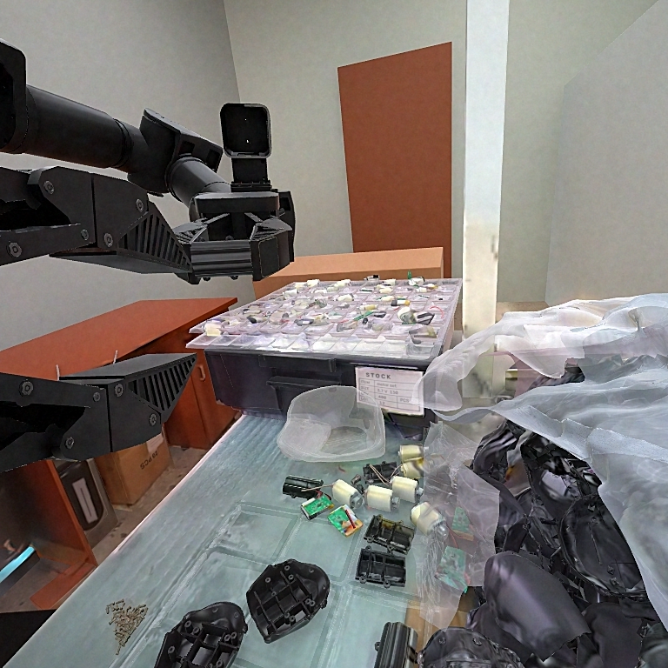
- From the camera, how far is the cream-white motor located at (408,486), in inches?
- 14.3 inches
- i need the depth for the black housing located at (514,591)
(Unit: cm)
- 22.1 centimetres
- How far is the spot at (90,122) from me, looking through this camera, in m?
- 0.534 metres
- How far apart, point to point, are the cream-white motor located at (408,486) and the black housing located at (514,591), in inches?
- 5.7 inches
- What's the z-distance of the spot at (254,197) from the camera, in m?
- 0.349 metres
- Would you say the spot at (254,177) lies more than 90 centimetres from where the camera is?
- no
